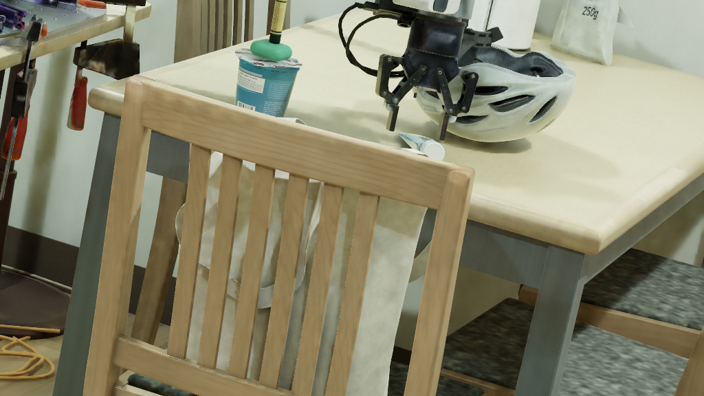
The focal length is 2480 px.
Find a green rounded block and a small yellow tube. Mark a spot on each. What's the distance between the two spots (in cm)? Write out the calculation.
Green rounded block: pixel (258, 46), depth: about 348.0 cm
Small yellow tube: pixel (278, 14), depth: about 347.2 cm
Offset in the image plane: about 5.2 cm
Depth offset = 348.0 - 347.2 = 0.8 cm
Total distance = sqrt(offset in the image plane^2 + depth offset^2) = sqrt(5.2^2 + 0.8^2) = 5.3 cm
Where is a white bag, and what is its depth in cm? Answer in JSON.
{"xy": [586, 40], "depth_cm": 443.6}
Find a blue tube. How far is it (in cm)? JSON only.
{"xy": [412, 141], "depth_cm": 348.2}
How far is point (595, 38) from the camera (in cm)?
442.6
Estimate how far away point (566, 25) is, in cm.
445.7
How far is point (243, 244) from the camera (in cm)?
321.9
